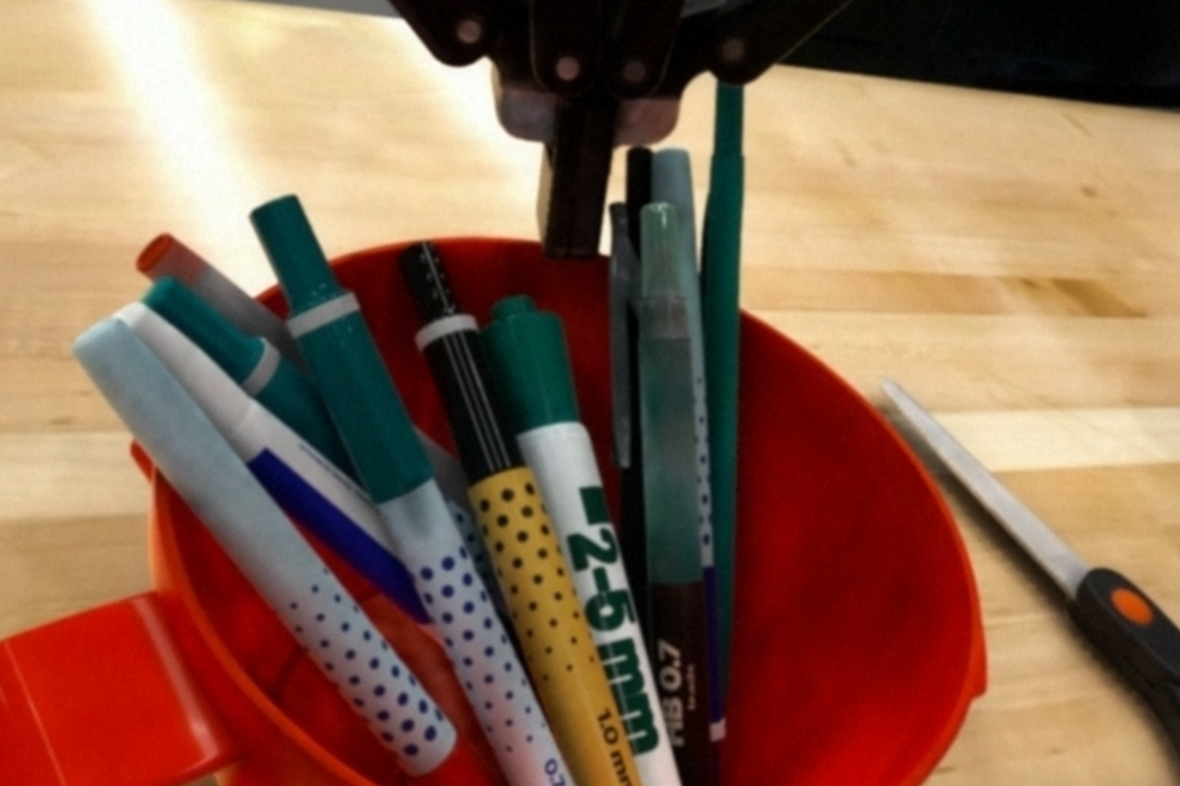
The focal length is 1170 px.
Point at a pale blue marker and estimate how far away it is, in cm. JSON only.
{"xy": [221, 497], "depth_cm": 16.8}
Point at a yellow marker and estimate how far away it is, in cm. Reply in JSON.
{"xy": [599, 761], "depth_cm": 19.9}
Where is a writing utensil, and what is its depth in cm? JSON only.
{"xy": [650, 286], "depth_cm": 23.3}
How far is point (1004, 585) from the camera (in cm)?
32.6
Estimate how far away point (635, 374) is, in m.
0.241
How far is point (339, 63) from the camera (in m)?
0.467
